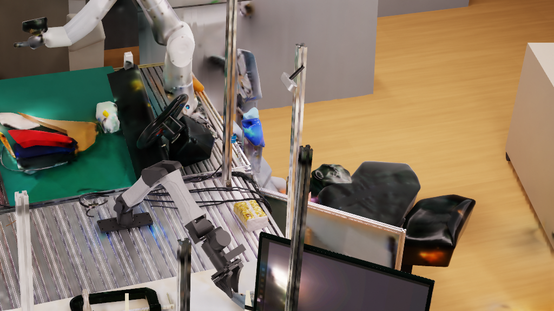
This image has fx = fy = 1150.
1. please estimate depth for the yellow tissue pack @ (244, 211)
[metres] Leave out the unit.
4.26
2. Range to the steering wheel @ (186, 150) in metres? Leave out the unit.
4.60
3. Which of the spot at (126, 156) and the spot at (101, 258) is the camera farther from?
spot at (126, 156)
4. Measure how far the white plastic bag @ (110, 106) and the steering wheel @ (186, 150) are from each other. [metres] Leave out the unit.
0.52
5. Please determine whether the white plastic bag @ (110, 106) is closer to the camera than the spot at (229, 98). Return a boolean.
false
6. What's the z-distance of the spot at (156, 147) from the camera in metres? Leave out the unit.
4.68
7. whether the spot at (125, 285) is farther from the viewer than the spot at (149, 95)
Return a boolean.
false
